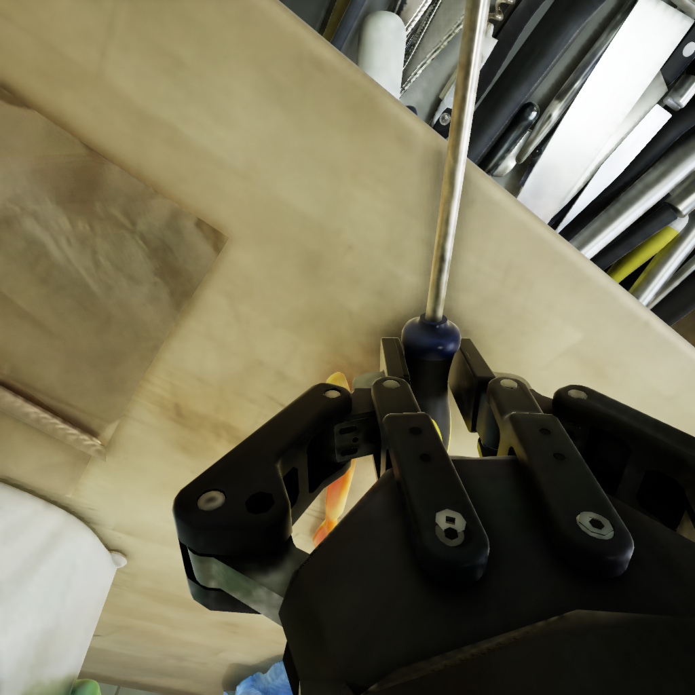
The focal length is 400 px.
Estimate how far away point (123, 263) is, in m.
0.151
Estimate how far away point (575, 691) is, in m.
0.033
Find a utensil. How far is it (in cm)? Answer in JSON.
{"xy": [514, 138], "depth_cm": 28.2}
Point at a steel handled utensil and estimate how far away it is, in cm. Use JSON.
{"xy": [687, 202], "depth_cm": 28.7}
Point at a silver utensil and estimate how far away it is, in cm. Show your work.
Location: (600, 231)
Endpoints: (631, 185), (651, 206)
Size in pixels = sqrt((651 - 631)**2 + (206 - 185)**2) = 29 px
Real size ~ 2.1 cm
Depth = focal length * real size / size in pixels = 400 * 2.1 / 29 = 29.0 cm
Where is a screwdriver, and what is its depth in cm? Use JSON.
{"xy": [421, 350], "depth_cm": 14.5}
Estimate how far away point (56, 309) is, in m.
0.164
